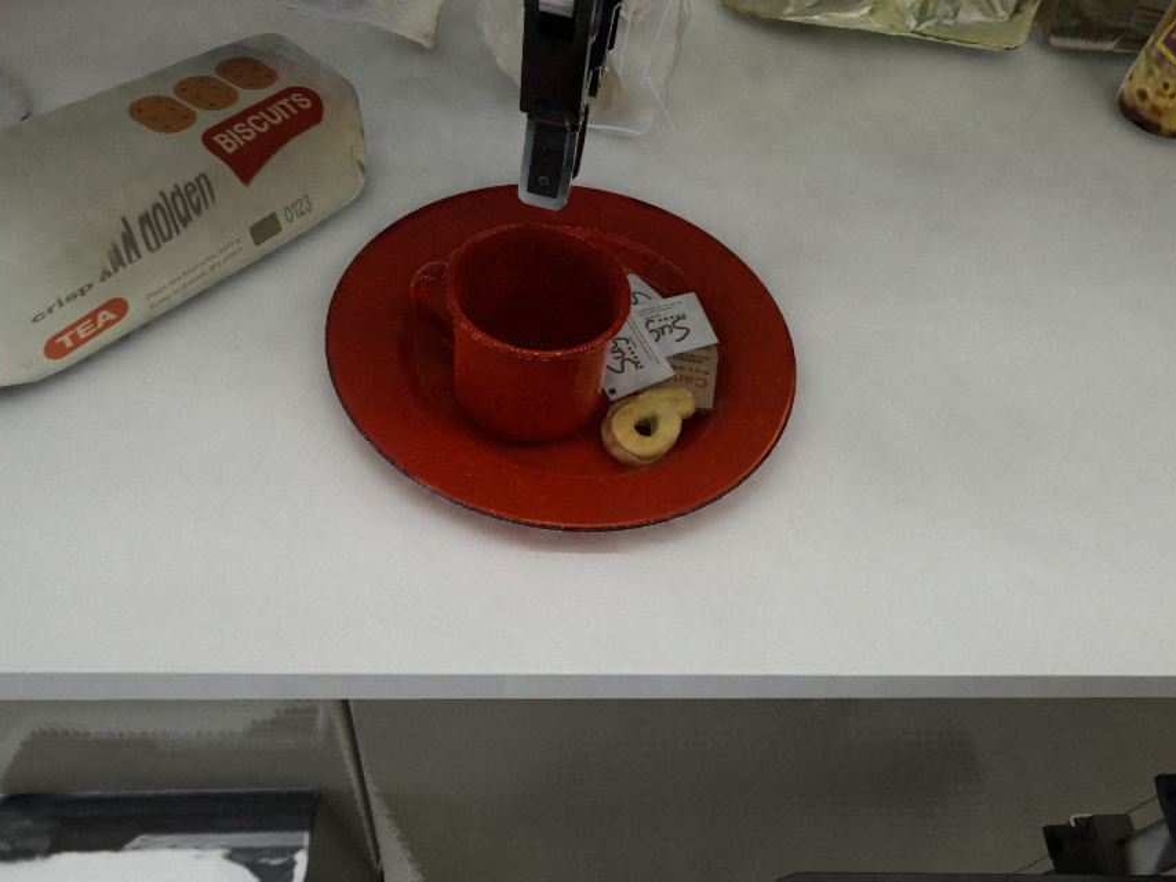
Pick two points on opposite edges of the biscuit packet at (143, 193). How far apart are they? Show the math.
True size ≈ 11.6 cm
Edge pixels: (103, 91), (185, 300)
Apparent size = √((185 - 103)² + (300 - 91)²) = 225 px
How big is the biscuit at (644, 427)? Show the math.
True size ≈ 5.3 cm
Edge pixels: (602, 441), (694, 412)
Apparent size = √((694 - 602)² + (441 - 412)²) = 96 px
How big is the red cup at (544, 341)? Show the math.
True size ≈ 10.8 cm
Edge pixels: (487, 230), (585, 420)
Apparent size = √((585 - 487)² + (420 - 230)²) = 214 px
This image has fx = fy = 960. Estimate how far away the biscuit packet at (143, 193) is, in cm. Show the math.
Distance = focal length · true size / apparent size = 960 · 11.6 / 225 = 49.5 cm
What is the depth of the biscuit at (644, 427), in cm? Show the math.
Distance = focal length · true size / apparent size = 960 · 5.3 / 96 = 53.0 cm
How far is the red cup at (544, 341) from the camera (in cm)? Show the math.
Distance = focal length · true size / apparent size = 960 · 10.8 / 214 = 48.4 cm
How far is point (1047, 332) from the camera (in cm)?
64.6
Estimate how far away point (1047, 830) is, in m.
0.48
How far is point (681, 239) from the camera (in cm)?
60.6
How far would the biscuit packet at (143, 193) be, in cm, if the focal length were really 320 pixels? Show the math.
Distance = focal length · true size / apparent size = 320 · 11.6 / 225 = 16.5 cm
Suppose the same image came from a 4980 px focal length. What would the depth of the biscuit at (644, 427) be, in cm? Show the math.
Distance = focal length · true size / apparent size = 4980 · 5.3 / 96 = 274.9 cm
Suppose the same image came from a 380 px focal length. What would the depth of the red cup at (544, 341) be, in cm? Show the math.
Distance = focal length · true size / apparent size = 380 · 10.8 / 214 = 19.2 cm
